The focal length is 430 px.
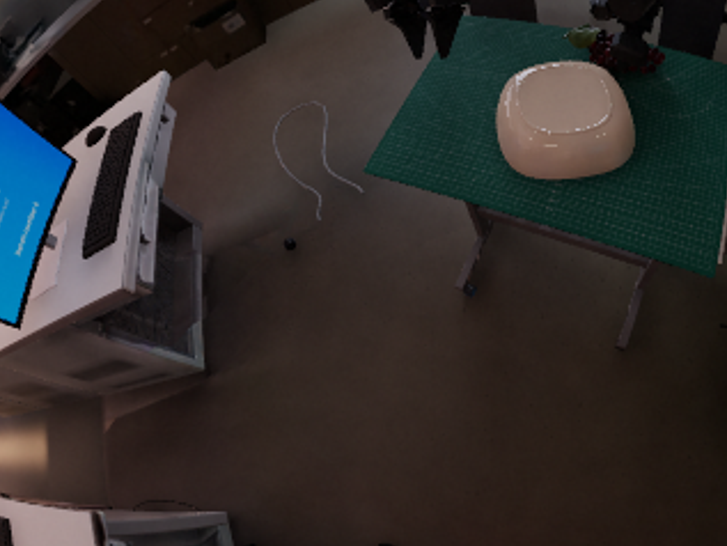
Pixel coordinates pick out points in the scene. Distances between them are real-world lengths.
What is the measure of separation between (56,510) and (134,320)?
840mm

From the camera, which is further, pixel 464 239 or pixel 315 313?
pixel 315 313

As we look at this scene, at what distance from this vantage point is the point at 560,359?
1.158 meters

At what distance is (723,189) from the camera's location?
472 millimetres

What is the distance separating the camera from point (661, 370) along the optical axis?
3.323 ft

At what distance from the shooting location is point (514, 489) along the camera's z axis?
108.0cm

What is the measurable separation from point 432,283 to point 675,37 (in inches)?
40.77

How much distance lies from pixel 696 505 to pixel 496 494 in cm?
60.2

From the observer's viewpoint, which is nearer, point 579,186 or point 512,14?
point 579,186

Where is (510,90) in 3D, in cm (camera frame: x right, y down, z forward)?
(23.4, -29.5, 62.0)

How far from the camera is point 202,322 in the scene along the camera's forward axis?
5.775 ft

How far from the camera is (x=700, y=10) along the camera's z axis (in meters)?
0.565

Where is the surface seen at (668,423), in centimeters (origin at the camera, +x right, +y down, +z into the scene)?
(84.7, 46.0, 95.4)

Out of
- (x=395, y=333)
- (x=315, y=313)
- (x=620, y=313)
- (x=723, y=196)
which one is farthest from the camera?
(x=315, y=313)

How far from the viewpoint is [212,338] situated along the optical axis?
1709 millimetres

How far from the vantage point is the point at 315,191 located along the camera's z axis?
1745 mm

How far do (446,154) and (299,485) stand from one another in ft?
3.910
